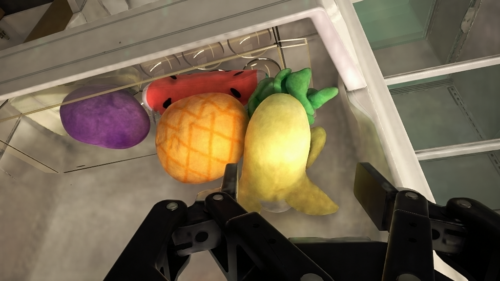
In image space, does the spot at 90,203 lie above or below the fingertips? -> In the image, the spot at 90,203 is below the fingertips.
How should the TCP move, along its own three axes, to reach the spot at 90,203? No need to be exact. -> In the gripper's frame, the offset from the fingertips to the spot at 90,203 is 24 centimetres to the left, 13 centimetres down and 18 centimetres forward.
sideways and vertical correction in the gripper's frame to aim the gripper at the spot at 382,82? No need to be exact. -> To line the gripper up with the spot at 382,82 in its own frame, it should move 14 centimetres to the right and 3 centimetres up.
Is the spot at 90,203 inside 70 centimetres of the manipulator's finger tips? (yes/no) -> yes
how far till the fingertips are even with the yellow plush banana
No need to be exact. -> I'd say 4 centimetres.
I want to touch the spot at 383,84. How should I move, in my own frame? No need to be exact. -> The spot at 383,84 is 14 centimetres to the right, 3 centimetres up and 19 centimetres forward.
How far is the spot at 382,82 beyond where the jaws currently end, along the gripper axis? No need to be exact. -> Around 19 centimetres to go.
